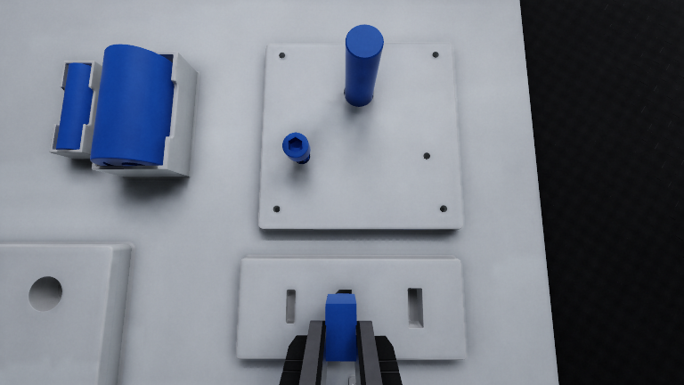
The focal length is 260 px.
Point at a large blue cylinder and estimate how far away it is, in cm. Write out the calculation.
Pixel: (125, 85)
Endpoints: (127, 165), (142, 48)
Span in pixels = sqrt((142 - 127)**2 + (165 - 48)**2) = 118 px
True span ~ 5.9 cm
Distance from the camera = focal length * true span / span in pixels = 260 * 5.9 / 118 = 13.0 cm
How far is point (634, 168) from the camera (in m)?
0.16
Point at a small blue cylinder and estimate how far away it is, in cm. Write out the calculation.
Pixel: (294, 143)
Endpoints: (296, 131), (296, 161)
Span in pixels = 161 - 131 = 30 px
True span ~ 1.4 cm
Distance from the camera = focal length * true span / span in pixels = 260 * 1.4 / 30 = 12.1 cm
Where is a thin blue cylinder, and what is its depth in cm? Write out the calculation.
Pixel: (75, 119)
Endpoints: (70, 149), (83, 64)
Span in pixels = sqrt((83 - 70)**2 + (149 - 64)**2) = 86 px
True span ~ 5.0 cm
Distance from the camera = focal length * true span / span in pixels = 260 * 5.0 / 86 = 15.1 cm
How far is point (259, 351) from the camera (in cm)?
13.0
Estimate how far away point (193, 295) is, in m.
0.14
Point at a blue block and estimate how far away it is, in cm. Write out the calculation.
Pixel: (346, 348)
Endpoints: (325, 327), (355, 327)
Span in pixels = 355 - 325 = 30 px
True span ~ 1.1 cm
Distance from the camera = focal length * true span / span in pixels = 260 * 1.1 / 30 = 9.5 cm
